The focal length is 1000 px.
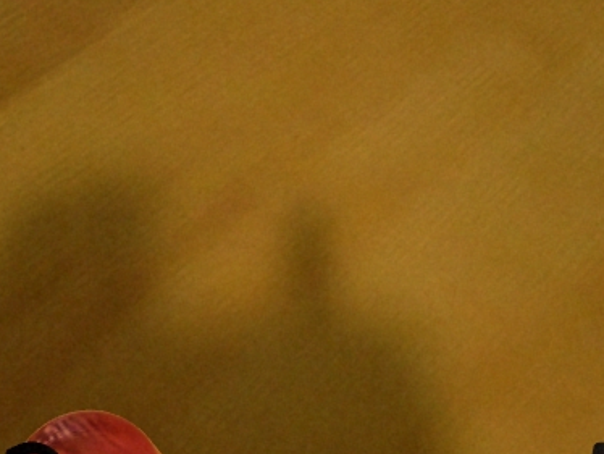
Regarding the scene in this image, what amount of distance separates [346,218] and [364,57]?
5.0cm

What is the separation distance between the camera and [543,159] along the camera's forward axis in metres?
0.264

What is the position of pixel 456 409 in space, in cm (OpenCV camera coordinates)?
(3.7, 4.3, 23.7)

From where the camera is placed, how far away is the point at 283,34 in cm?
28.6

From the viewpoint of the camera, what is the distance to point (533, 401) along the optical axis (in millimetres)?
236

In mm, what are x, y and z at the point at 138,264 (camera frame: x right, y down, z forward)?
(-42, 10, 259)

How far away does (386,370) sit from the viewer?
0.242 metres

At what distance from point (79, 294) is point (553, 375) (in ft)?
0.393

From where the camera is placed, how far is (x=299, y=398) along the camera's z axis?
0.240 meters

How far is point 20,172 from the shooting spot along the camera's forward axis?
273mm

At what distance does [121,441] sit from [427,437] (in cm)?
9.4

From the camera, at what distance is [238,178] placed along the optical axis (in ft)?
0.877

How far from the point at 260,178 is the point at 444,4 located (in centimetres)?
7.5

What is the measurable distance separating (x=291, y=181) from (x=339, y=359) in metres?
0.051

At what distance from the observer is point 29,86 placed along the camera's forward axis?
0.285 metres

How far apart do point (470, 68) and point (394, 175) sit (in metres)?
0.039

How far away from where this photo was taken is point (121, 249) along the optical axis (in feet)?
0.855

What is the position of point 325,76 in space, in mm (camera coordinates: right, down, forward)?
(7, -42, 279)
